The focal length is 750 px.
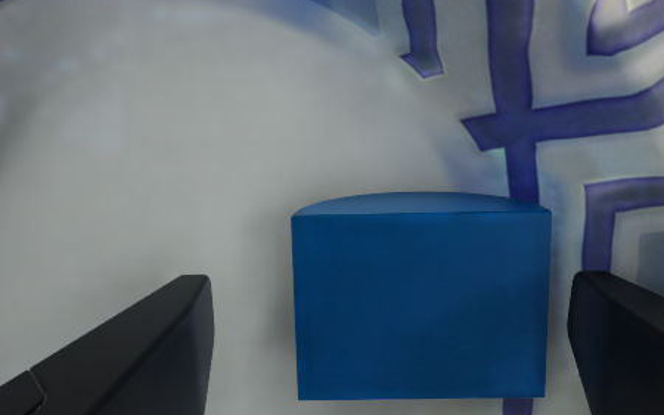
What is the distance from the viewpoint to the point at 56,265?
0.12 metres

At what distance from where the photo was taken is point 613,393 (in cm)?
9.3

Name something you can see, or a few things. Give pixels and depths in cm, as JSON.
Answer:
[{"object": "blue block", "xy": [487, 260], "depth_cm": 11.1}]

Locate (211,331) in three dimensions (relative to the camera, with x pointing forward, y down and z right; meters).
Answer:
(0.107, 0.018, -0.017)

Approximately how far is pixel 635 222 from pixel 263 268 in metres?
0.06

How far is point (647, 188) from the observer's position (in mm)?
97

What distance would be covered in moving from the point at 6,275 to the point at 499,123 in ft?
0.27

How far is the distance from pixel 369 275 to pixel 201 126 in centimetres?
3.6

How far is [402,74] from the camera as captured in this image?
0.388 ft

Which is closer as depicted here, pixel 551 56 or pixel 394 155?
pixel 551 56

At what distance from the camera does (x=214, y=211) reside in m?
0.12

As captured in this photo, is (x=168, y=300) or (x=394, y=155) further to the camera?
(x=394, y=155)

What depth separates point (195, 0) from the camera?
11.4cm

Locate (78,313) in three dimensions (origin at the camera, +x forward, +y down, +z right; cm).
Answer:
(12.4, 1.8, -4.2)

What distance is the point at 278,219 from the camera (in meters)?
0.12

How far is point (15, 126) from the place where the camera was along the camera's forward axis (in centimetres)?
11.7

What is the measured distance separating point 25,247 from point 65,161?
0.051ft

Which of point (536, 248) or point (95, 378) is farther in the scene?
point (536, 248)
